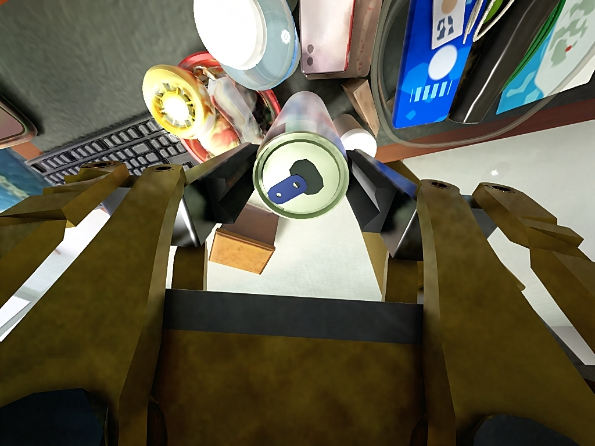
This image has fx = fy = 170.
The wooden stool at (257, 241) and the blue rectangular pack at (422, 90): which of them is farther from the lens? the wooden stool
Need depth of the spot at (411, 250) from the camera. 0.060 metres
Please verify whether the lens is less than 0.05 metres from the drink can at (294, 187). no
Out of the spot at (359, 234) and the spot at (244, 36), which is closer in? the spot at (244, 36)
